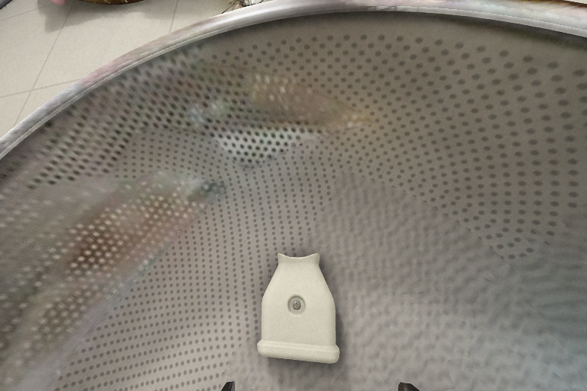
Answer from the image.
grip width for the white plastic housing: 1.3 inches
